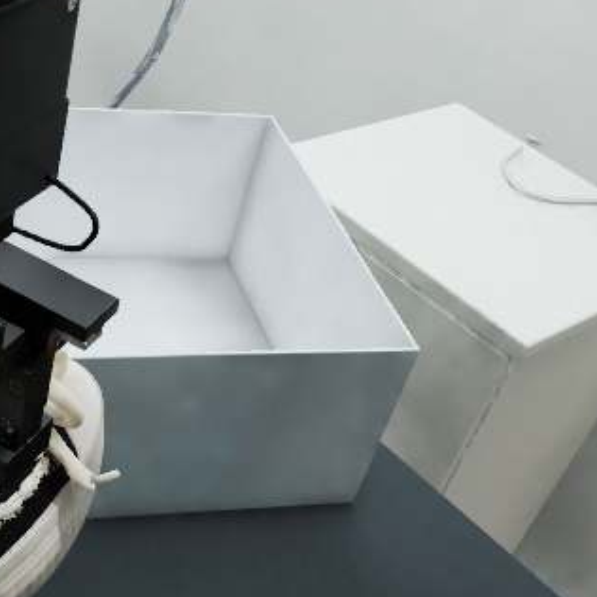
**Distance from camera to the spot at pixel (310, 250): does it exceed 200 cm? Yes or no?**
No

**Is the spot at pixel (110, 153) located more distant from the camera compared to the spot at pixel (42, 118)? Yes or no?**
Yes

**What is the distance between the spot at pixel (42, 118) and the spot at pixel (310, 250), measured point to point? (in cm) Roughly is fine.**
54 cm

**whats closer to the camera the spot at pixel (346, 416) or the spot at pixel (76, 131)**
The spot at pixel (346, 416)

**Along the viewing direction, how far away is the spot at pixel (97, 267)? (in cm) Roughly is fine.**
90 cm

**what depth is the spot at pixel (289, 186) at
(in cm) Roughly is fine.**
85 cm

